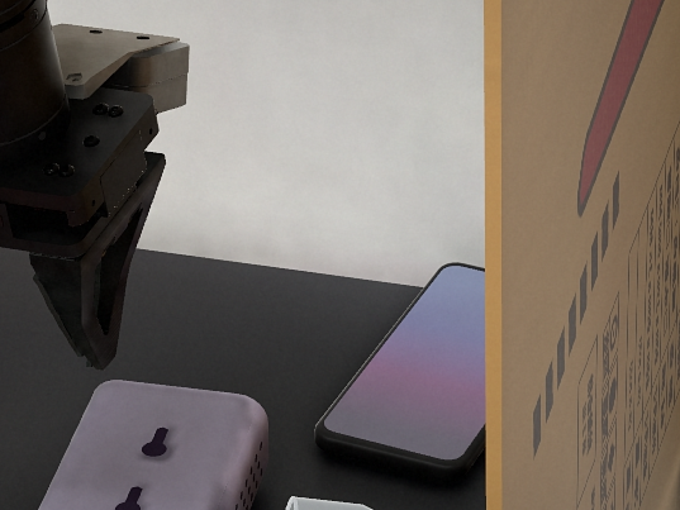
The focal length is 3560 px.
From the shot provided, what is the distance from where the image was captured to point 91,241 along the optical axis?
48.98 inches

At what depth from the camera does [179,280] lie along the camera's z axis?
159.0 cm

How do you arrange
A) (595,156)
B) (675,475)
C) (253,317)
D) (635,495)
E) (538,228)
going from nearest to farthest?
(538,228)
(595,156)
(635,495)
(675,475)
(253,317)

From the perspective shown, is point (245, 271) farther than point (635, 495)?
Yes

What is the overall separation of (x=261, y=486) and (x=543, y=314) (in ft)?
1.13

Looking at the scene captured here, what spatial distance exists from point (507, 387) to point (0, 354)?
1.607 ft

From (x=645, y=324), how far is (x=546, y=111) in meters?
0.26

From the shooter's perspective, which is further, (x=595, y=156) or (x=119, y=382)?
(x=119, y=382)

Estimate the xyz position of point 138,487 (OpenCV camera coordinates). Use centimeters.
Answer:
(-7.8, 9.1, 138.4)

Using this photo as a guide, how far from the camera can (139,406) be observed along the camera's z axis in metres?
1.43

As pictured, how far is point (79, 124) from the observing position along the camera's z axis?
4.135 ft

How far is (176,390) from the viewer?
144.1 cm

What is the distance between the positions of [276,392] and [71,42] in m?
0.26

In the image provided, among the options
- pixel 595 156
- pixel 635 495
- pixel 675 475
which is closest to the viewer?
pixel 595 156

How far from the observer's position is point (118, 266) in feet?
4.26

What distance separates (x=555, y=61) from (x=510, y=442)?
11.9 cm

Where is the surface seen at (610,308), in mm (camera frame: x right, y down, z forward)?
(96, 19, 1260)

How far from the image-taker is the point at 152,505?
1.37m

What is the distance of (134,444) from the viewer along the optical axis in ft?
4.62

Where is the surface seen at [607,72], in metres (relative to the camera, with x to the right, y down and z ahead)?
(0.090, -0.061, 1.194)

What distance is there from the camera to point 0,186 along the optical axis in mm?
1235

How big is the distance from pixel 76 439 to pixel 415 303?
0.672ft

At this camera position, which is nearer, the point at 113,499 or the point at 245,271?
the point at 113,499
